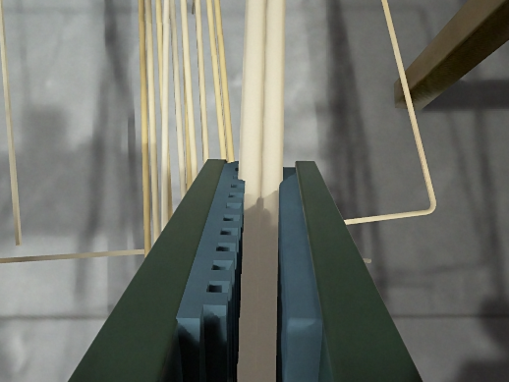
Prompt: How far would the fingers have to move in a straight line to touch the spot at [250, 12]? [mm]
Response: 37 mm

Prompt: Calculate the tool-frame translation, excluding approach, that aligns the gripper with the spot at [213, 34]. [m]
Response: left: 0.027 m and up: 0.028 m

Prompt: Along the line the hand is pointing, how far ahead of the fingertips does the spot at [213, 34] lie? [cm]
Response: 17.0 cm

